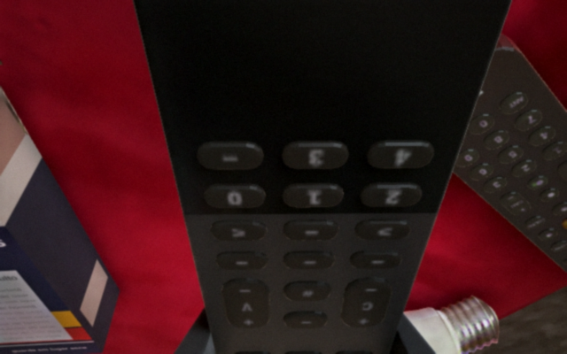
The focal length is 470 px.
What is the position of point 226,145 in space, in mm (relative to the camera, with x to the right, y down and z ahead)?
(-8, -4, 66)

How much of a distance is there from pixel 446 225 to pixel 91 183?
15.8 centimetres

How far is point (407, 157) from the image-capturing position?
2.66 inches

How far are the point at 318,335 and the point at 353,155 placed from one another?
0.182ft

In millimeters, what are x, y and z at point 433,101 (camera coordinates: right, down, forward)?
(20, -10, 62)

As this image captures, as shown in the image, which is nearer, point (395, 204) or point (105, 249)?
point (395, 204)

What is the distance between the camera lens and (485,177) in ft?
0.563

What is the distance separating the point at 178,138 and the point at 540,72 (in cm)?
14.5

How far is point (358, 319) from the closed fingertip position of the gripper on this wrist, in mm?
27

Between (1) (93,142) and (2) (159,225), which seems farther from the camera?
(2) (159,225)

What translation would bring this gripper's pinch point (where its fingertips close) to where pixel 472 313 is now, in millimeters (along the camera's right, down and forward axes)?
(93, 33, 120)

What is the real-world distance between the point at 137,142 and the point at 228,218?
115 mm

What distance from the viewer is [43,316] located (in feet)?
0.665

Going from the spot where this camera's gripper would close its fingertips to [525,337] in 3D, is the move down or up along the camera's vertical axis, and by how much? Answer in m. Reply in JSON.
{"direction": "down", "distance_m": 0.064}

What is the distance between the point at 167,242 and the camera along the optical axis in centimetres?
22.4

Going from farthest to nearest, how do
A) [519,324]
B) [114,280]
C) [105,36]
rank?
[519,324] → [114,280] → [105,36]

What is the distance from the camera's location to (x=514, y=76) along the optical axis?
0.142 meters

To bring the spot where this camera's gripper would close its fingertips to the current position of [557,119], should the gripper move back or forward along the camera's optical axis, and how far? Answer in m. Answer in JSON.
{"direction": "forward", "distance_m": 0.031}

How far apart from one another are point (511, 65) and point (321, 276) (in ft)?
0.306

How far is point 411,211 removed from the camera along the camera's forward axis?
77 millimetres

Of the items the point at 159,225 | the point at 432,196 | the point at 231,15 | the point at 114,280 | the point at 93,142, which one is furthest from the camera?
the point at 114,280

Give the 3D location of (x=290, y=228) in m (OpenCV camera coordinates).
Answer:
(0.001, 0.009, 0.079)

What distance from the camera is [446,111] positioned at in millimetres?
63

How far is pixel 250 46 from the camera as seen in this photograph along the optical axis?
56 millimetres

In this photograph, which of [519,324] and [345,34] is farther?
[519,324]

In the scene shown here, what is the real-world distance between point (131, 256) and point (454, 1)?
0.689 feet

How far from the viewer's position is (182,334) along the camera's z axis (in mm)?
284
